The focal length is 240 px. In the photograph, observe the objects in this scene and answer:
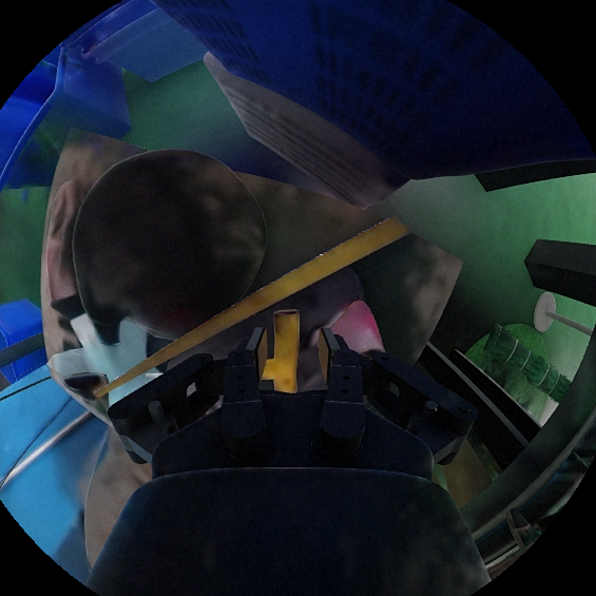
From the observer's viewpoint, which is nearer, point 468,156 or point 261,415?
point 261,415

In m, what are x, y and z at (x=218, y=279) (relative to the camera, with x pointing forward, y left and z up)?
(0.170, 0.059, 0.014)

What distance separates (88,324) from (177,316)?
0.148 metres

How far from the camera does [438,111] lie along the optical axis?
10.8 cm

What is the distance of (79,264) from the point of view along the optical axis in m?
0.165

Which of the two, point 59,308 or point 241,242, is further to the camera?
point 59,308

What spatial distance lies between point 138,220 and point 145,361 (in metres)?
0.131

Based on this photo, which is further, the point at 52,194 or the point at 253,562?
the point at 52,194

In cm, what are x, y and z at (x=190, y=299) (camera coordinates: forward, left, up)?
(16.8, 8.2, 0.0)

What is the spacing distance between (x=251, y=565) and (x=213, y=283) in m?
0.173

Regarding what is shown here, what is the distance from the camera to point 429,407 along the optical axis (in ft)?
0.224

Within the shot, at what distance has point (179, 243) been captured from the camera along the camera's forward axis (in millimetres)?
159

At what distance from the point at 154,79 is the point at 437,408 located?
114.3cm

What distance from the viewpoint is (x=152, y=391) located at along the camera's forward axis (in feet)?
0.243

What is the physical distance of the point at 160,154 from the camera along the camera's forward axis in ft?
0.498

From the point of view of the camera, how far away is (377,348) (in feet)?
0.553

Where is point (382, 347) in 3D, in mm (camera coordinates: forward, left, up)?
(170, -64, -37)

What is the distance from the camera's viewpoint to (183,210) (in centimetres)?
15.7

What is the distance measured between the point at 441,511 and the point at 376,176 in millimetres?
384

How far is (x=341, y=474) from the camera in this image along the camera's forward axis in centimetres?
2.4

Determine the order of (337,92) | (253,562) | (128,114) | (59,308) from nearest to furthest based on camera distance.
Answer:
(253,562) < (337,92) < (59,308) < (128,114)

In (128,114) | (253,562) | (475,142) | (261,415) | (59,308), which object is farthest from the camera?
(128,114)

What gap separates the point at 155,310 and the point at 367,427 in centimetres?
17.4
